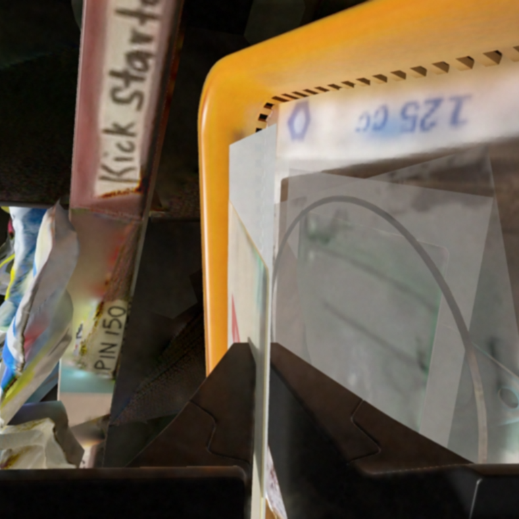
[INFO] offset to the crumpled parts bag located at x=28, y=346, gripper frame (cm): left: 9, then down: 4, then forward: 9
